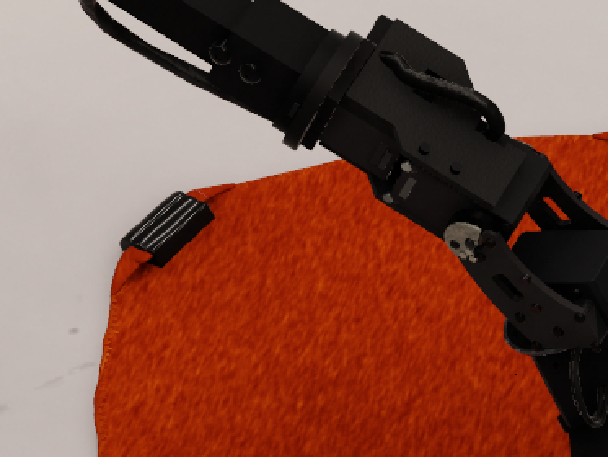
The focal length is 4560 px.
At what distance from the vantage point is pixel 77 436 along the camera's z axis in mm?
1841

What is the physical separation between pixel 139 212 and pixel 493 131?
0.316 metres

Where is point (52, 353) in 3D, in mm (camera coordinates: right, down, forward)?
(-104, 51, 1882)

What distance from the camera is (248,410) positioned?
184.4 centimetres

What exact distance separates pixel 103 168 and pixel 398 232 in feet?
0.455

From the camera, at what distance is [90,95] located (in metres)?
2.020

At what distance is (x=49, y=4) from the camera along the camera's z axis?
2075mm

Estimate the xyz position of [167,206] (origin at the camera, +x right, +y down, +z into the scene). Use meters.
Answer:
(-0.058, -0.009, 1.935)

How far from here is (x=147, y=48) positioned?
171.7 centimetres

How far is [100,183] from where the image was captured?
1.970 metres

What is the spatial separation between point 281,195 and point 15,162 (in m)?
0.121

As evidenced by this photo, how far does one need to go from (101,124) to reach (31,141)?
3.2 cm

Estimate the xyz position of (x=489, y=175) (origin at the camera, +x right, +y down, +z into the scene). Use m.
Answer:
(0.068, -0.019, 1.665)

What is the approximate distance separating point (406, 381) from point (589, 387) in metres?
0.154

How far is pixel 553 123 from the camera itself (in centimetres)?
198.9

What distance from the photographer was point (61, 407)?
1855 mm

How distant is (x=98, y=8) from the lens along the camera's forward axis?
170.6 centimetres

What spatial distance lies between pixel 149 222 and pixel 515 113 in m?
0.179
